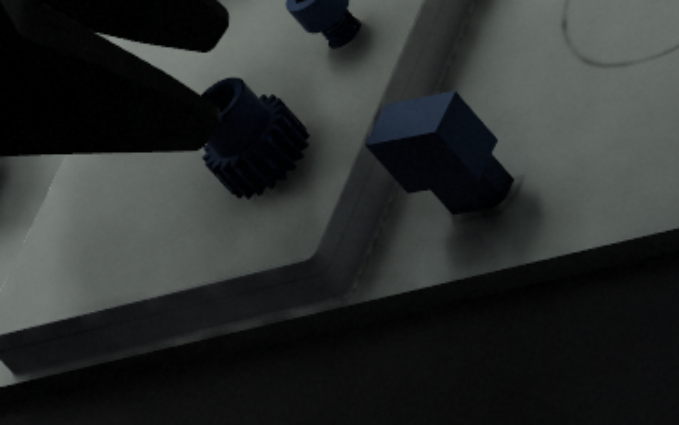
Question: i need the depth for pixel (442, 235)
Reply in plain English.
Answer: I'd say 1052 mm.

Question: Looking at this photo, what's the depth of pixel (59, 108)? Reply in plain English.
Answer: About 1047 mm from the camera.

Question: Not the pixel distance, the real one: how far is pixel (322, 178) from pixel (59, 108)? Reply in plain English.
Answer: I get 64 mm.

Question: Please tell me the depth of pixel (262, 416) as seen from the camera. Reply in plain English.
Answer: Somewhere near 1059 mm.

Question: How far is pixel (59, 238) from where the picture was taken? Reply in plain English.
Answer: Somewhere near 1126 mm.

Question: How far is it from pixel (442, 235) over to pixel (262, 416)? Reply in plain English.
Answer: Best guess: 57 mm.

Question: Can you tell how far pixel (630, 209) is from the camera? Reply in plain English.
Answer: Roughly 1013 mm.

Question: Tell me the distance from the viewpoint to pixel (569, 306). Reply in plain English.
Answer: Close to 1014 mm.

